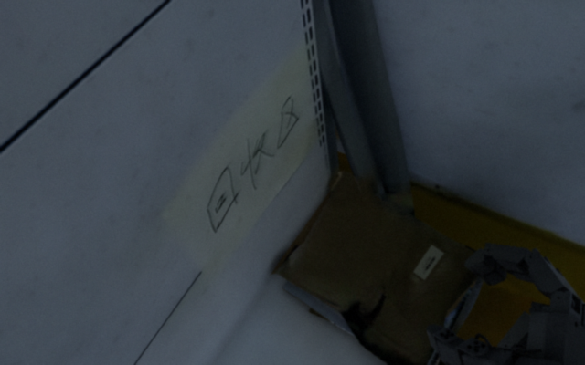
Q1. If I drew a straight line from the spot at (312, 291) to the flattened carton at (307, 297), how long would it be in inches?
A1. 1.0

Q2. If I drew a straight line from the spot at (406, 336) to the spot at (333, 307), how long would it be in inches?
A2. 4.5

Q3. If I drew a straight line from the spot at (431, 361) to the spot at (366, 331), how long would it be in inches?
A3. 3.9

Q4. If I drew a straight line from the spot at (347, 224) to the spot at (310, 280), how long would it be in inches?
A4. 4.9

